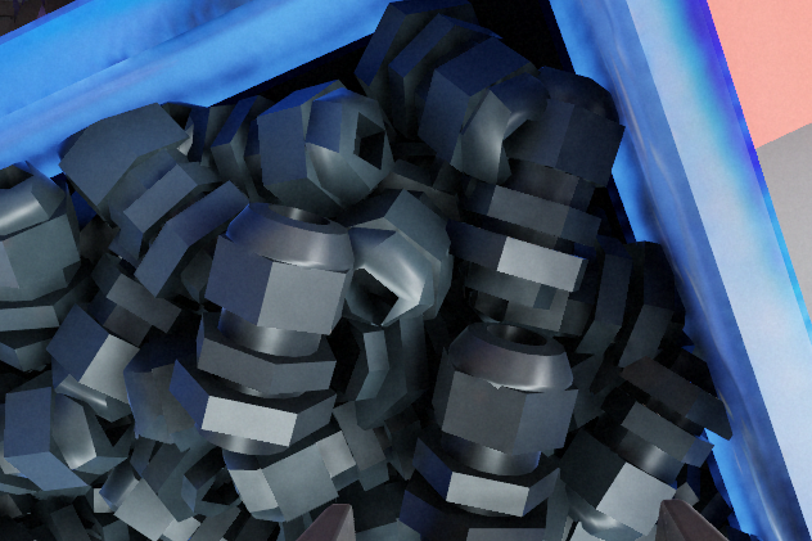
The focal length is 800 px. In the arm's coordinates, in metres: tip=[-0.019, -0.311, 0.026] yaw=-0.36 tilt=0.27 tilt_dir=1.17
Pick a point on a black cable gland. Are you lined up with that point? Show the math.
Black cable gland: pixel (500, 409)
Going straight down, the gripper lands at: (501, 525)
Error right in the picture ≈ -0.001 m
Error up in the picture ≈ 0.019 m
Picture right, in the arm's axes = (cos(yaw), sin(yaw)) = (cos(-0.36), sin(-0.36)) = (0.936, -0.352)
Picture up, in the arm's axes = (-sin(yaw), cos(yaw)) = (0.352, 0.936)
Move = error right × picture right + error up × picture up = -0.001 × (0.936, -0.352) + 0.019 × (0.352, 0.936) = (0.006, 0.018) m
Goal = tip + move = (-0.019, -0.311) + (0.006, 0.018) = (-0.013, -0.293) m
Length of the move = √(0.006² + 0.018²) = 0.019 m
Lined up (within 0.02 m)? 0.019 < 0.02, so yes
